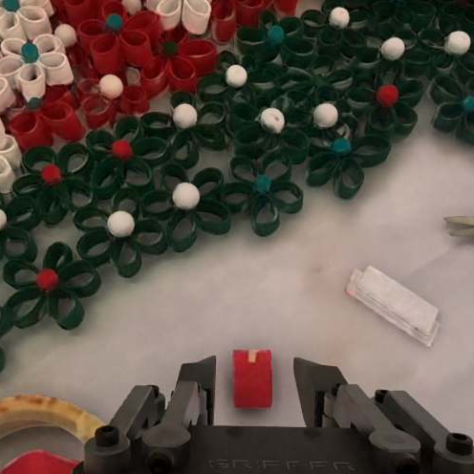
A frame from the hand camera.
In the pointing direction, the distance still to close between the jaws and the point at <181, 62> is 94 mm.
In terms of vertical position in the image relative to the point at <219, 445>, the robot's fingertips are further up.
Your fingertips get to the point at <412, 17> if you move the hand 104 mm right, 188 mm up and 112 mm forward.
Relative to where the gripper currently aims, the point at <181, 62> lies 41 mm left and 157 mm up.
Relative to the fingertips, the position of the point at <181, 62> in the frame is higher.
